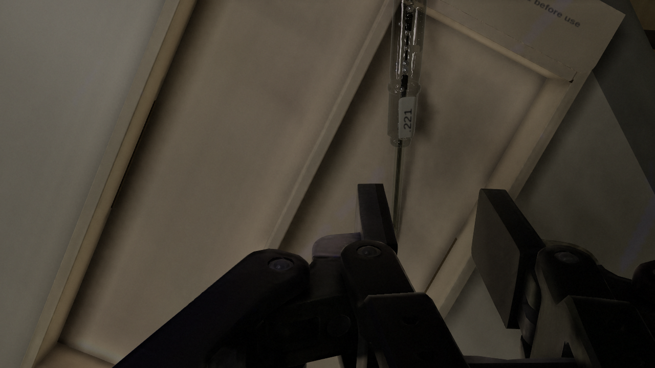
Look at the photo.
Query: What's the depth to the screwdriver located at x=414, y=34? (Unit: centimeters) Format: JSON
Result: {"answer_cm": 26.1}
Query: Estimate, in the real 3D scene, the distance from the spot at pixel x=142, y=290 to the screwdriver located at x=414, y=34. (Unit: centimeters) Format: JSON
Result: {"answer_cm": 19.5}
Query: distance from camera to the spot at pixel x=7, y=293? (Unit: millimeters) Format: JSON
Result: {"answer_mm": 329}
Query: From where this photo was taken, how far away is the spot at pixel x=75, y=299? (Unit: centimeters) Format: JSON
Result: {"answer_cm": 32.9}
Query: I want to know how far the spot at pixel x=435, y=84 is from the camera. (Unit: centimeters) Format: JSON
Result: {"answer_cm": 30.3}
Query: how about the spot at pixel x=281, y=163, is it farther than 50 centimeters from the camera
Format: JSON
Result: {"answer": false}
